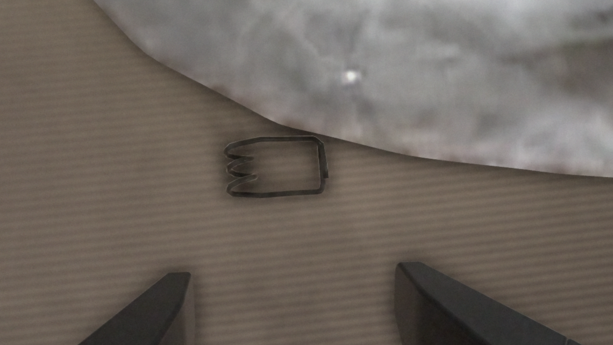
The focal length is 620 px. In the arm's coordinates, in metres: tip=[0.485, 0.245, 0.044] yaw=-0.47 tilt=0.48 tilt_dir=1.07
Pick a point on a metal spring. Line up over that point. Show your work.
Metal spring: pixel (324, 173)
Going straight down, the gripper lands at: (287, 291)
Gap right in the image ≈ 0.008 m
Gap up in the image ≈ 0.023 m
Image right, in the arm's axes = (cos(yaw), sin(yaw)) = (cos(-0.47), sin(-0.47)) = (0.892, -0.453)
Image up, in the arm's axes = (-sin(yaw), cos(yaw)) = (0.453, 0.892)
Move = gap right × image right + gap up × image up = 0.008 × (0.892, -0.453) + 0.023 × (0.453, 0.892) = (0.018, 0.017) m
Goal = tip + move = (0.485, 0.245) + (0.018, 0.017) = (0.503, 0.262) m
Distance to move = √(0.018² + 0.017²) = 0.025 m
Lined up to begin with (within 0.02 m)? 0.025 ≥ 0.02, so no
